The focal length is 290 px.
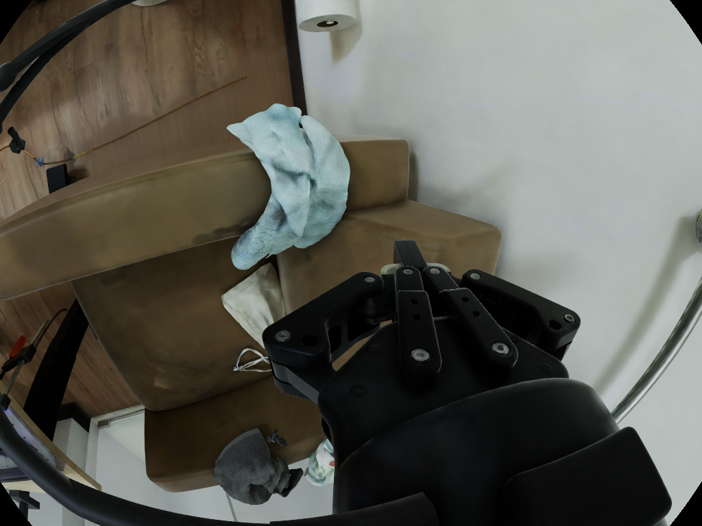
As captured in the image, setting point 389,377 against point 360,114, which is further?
point 360,114

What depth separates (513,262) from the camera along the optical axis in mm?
366

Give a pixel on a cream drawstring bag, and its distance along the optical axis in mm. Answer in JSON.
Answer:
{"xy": [256, 292], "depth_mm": 601}

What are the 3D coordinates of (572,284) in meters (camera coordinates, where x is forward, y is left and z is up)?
(0.282, -0.279, -0.027)

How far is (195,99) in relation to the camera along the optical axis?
745 millimetres

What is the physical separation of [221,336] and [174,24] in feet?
3.338

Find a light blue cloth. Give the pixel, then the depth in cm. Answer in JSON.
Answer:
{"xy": [308, 185], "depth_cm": 30.7}

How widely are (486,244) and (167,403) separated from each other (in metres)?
0.876

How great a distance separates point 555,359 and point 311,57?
0.918 m

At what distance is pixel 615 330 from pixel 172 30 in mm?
1305

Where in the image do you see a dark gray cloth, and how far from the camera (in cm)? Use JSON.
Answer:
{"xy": [264, 477], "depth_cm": 48.5}

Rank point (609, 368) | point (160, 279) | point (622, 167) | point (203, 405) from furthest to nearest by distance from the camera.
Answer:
point (203, 405)
point (160, 279)
point (609, 368)
point (622, 167)

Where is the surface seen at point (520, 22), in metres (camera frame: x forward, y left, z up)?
(0.207, -0.200, 0.284)

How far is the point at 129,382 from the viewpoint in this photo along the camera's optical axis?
55.5 centimetres

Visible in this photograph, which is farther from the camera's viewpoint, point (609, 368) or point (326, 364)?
point (609, 368)

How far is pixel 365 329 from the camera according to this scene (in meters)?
0.126

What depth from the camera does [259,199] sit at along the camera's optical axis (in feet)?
1.098

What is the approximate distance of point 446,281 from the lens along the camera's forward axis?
0.118 m

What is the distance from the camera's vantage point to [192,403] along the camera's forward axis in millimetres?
690

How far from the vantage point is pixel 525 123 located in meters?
0.273
